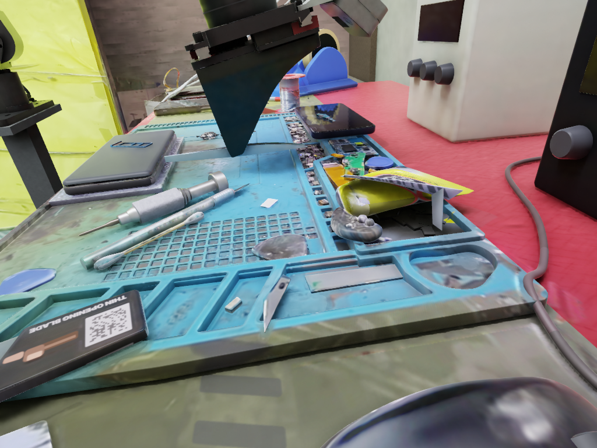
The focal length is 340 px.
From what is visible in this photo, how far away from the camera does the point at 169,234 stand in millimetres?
231

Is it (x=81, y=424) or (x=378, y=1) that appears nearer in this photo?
(x=81, y=424)

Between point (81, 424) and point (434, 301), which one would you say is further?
point (434, 301)

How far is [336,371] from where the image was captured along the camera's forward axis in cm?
13.4

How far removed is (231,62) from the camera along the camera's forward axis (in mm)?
259

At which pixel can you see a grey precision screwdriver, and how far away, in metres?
(148, 207), 0.242 metres

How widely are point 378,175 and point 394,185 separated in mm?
18

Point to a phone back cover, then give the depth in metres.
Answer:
(113, 167), 0.305 metres

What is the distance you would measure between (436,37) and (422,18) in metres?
0.045

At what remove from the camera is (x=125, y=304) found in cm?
15.5

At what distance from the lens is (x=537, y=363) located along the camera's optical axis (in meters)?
0.132

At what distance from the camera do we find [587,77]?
0.212 metres

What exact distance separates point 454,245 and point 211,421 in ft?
0.482

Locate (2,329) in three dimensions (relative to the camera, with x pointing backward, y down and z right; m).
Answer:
(-0.153, 0.047, -0.132)

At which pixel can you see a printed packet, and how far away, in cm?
(439, 193), 19.4 cm

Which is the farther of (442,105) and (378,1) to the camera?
(442,105)

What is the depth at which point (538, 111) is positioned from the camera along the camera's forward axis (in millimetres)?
369

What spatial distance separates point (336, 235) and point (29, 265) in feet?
0.608

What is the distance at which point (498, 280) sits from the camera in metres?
0.162

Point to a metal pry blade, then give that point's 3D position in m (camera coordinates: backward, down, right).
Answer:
(63, 346), at (-0.136, 0.048, -0.093)

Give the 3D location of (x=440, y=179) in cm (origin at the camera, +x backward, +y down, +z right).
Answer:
(-25.3, -3.3, 10.4)
